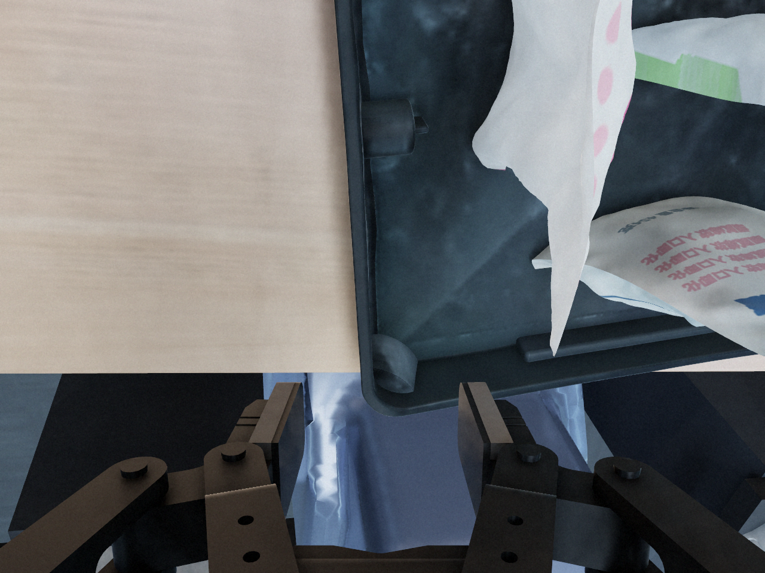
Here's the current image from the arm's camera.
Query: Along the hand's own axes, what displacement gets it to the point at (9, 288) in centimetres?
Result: Looks like 15.2 centimeters to the left, 1.5 centimeters up and 8.8 centimeters forward.
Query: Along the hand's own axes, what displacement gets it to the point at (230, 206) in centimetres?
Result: Looks like 6.1 centimeters to the left, 4.8 centimeters up and 9.5 centimeters forward.
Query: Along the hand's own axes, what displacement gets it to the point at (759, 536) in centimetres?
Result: Looks like 28.1 centimeters to the right, 21.4 centimeters down and 24.1 centimeters forward.
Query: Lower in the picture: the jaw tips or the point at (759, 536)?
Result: In the picture, the point at (759, 536) appears lower than the jaw tips.
